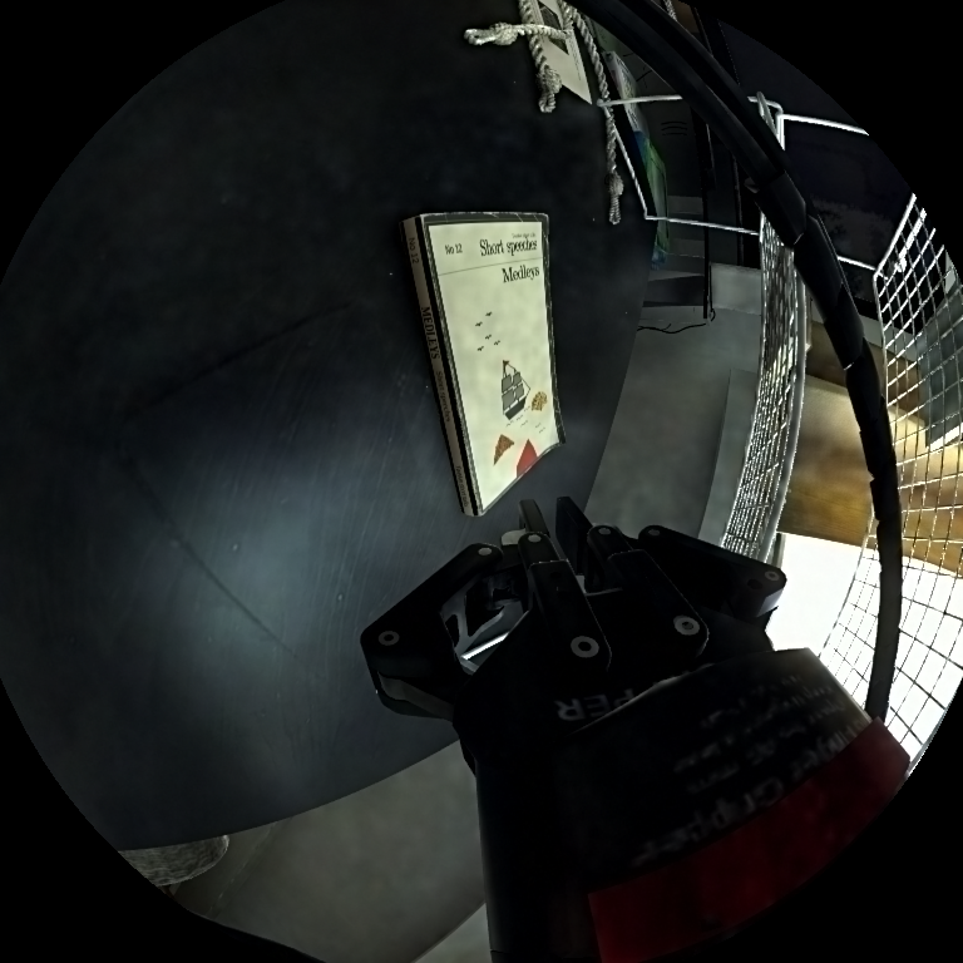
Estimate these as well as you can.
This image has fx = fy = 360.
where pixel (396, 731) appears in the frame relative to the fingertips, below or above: below
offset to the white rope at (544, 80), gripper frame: right 24 millimetres, up 320 millimetres, forward 86 millimetres
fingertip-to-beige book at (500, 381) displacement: left 15 millimetres, up 60 millimetres, forward 62 millimetres
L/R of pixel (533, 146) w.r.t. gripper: right
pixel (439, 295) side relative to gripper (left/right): left
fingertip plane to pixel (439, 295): 18 millimetres
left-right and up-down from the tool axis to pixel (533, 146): right 15 millimetres, up 252 millimetres
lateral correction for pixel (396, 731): left 101 millimetres
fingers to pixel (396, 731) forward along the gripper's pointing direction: 14 millimetres
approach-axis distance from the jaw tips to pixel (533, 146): 101 millimetres
